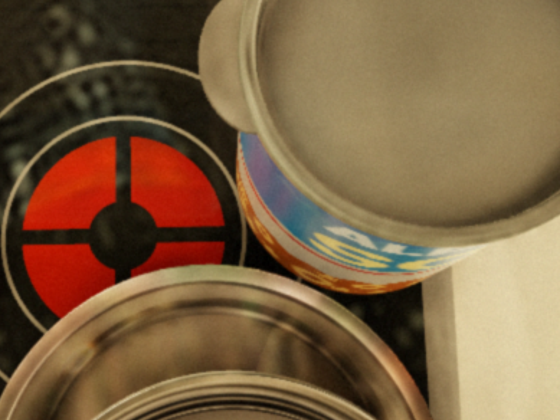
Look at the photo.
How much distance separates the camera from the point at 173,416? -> 17.3 centimetres
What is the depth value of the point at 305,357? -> 20.5 centimetres
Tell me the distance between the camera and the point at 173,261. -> 20.9 centimetres
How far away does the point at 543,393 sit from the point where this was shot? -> 21.3 centimetres
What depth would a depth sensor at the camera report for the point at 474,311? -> 21.6 centimetres
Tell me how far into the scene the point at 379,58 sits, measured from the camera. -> 14.3 centimetres
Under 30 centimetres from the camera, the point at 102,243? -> Yes
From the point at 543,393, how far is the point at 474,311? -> 2.5 centimetres
